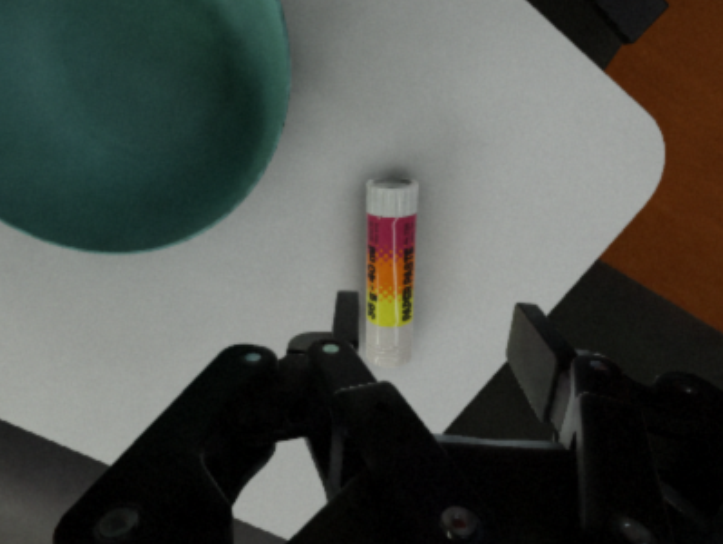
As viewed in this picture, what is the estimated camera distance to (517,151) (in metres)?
0.287

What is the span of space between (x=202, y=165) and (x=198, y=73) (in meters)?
0.050

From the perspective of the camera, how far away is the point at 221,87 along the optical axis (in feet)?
0.869

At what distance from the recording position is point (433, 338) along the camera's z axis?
1.092 feet

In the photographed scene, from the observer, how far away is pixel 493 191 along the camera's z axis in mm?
296

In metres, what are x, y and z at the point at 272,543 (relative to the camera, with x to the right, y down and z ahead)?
(-0.122, 0.369, 0.676)

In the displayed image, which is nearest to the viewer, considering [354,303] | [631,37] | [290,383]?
[290,383]

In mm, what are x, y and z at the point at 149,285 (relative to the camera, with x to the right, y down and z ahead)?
(-136, 8, 312)

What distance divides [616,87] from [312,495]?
351 millimetres

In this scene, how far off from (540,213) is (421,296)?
92 mm

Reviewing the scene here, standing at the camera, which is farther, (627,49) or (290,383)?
(627,49)

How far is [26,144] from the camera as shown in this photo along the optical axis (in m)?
0.255

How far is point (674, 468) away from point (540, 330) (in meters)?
0.046

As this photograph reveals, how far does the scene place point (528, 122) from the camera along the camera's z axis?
281mm

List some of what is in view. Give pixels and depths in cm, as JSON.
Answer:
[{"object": "teal bowl", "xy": [151, 115], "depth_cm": 26.9}]

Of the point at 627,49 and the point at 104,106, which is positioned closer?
the point at 104,106

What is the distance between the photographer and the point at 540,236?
1.009 feet

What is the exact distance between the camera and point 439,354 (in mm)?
338
